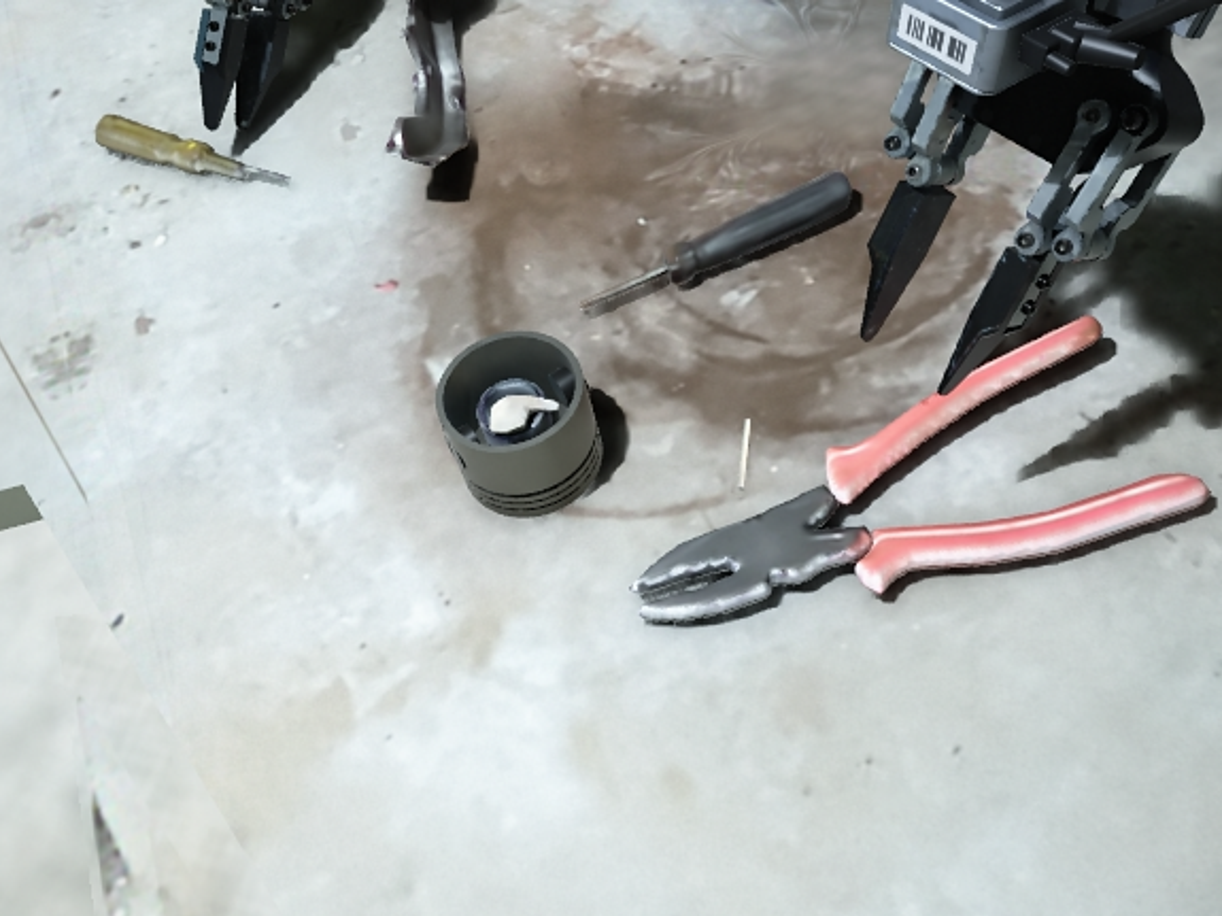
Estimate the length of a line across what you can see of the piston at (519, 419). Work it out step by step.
Physical size: about 7.8 cm
Opposite edges: (486, 337), (556, 511)
Size in the image = sqrt((556 - 486)^2 + (511 - 337)^2) = 188 px
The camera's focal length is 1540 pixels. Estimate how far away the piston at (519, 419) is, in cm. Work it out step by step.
Depth = focal length * physical size / size in the image = 1540 * 7.8 / 188 = 63.9 cm
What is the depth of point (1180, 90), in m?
0.473
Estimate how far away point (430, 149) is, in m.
0.742
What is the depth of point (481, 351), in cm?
64.4
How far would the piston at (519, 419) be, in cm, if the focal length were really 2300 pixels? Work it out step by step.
Depth = focal length * physical size / size in the image = 2300 * 7.8 / 188 = 95.4 cm
